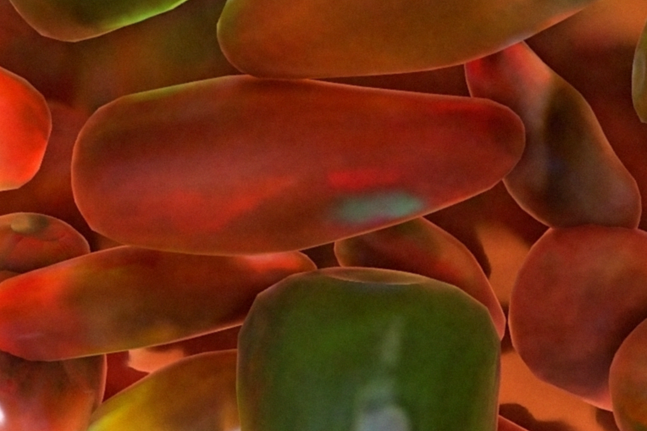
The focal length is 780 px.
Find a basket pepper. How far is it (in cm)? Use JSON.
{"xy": [183, 146], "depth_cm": 12.4}
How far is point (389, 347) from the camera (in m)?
0.113
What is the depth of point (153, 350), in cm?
19.9
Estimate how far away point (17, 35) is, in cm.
17.2
